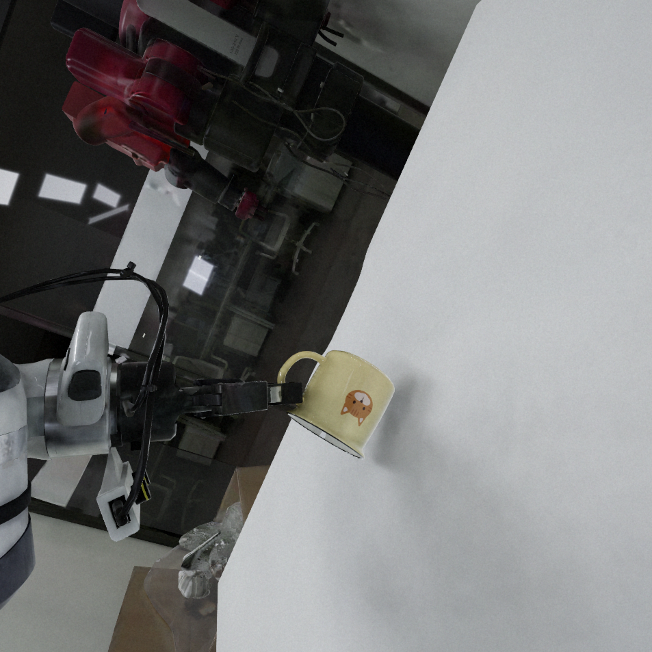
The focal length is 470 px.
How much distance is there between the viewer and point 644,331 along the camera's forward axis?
0.925 feet

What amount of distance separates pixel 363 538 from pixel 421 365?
19.0 cm

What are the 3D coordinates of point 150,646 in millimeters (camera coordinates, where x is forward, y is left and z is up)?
(1707, 636, -1157)

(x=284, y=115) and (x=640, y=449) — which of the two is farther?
(x=284, y=115)

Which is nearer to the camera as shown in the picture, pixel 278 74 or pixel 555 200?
pixel 555 200

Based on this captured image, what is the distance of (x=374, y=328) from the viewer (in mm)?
688

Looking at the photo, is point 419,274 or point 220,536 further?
point 220,536

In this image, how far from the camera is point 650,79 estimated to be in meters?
0.36

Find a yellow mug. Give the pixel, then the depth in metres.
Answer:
[347,381], 0.479 metres

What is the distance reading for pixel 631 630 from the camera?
22.8cm

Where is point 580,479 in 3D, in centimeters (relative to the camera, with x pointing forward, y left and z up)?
(28.4, -15.2, -9.2)

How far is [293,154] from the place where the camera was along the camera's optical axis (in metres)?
1.78

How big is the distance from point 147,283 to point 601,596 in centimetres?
37.3

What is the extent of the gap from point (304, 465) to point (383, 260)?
0.35m

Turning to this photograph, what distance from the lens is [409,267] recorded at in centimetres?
65.5

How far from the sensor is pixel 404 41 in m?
1.87

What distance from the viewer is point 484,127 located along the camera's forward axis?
23.84 inches

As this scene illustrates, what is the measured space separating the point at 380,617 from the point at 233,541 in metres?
1.52
